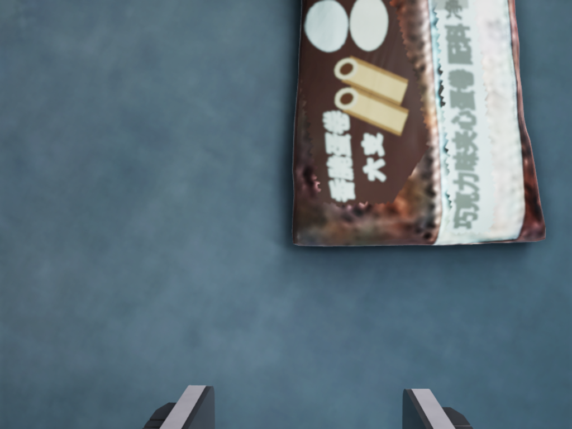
Point (137, 87) is at a depth of 9 inches.
Measured in 3D, the distance from the brown snack package near (414, 120) to point (137, 87) is 5 inches.
Comparing how far the brown snack package near (414, 120) and point (10, 0) are from the camera, the farther is point (10, 0).
